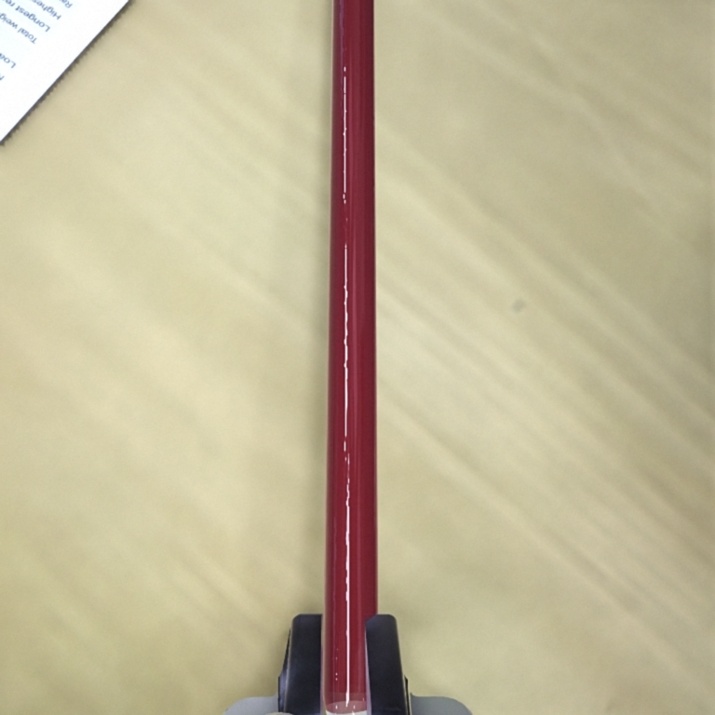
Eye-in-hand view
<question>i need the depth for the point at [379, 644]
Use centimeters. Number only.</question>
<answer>14.9</answer>
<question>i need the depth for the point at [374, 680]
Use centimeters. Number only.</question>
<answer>13.8</answer>
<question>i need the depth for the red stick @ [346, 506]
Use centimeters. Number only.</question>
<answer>16.2</answer>
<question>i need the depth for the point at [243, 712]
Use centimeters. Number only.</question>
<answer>13.3</answer>
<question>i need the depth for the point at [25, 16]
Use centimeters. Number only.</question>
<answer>21.7</answer>
